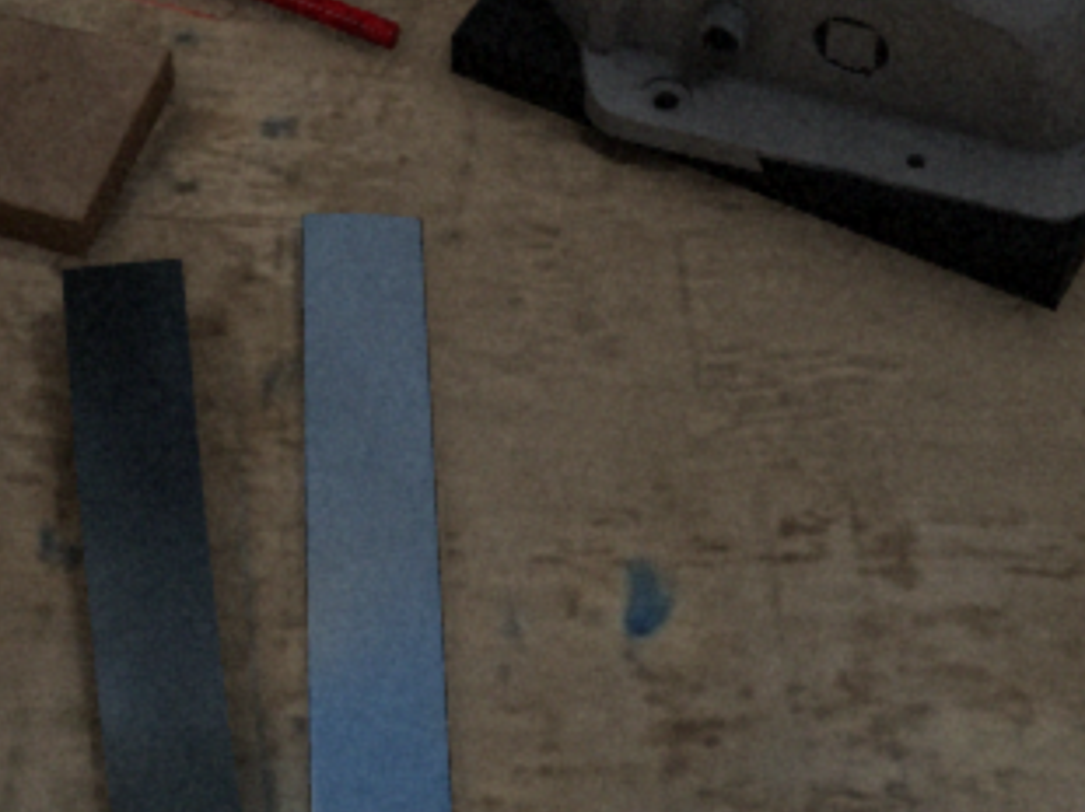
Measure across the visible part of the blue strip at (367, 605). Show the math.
Actual size ≈ 3.7 cm
Edge pixels: (308, 606), (440, 604)
Size in the image = √((440 - 308)² + (606 - 604)²) = 132 px
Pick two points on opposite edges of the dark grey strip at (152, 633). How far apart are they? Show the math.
Actual size ≈ 3.4 cm
Edge pixels: (91, 641), (216, 626)
Size in the image = √((216 - 91)² + (641 - 626)²) = 126 px
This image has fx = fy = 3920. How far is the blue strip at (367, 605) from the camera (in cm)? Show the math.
Distance from the camera = focal length × actual size / size in the image = 3920 × 3.7 / 132 = 109.9 cm
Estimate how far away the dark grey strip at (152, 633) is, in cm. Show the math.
Distance from the camera = focal length × actual size / size in the image = 3920 × 3.4 / 126 = 105.8 cm
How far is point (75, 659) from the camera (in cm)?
108.2
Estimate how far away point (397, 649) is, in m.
1.078
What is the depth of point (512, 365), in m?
1.149
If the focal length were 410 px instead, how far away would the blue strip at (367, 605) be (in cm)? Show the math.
Distance from the camera = focal length × actual size / size in the image = 410 × 3.7 / 132 = 11.5 cm
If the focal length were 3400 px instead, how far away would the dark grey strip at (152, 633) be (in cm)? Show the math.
Distance from the camera = focal length × actual size / size in the image = 3400 × 3.4 / 126 = 91.7 cm
